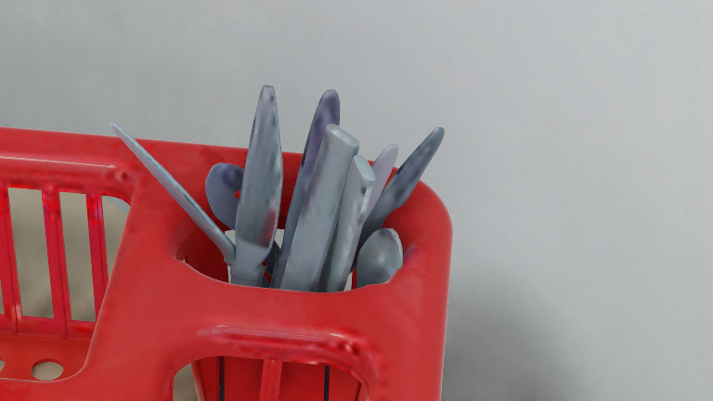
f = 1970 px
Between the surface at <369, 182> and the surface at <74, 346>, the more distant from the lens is the surface at <74, 346>.
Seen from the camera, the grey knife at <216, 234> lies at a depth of 56.8 cm.
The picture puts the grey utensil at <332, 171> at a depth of 53.4 cm.
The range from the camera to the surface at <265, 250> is 56.6 cm.
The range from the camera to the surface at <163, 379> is 51.7 cm.
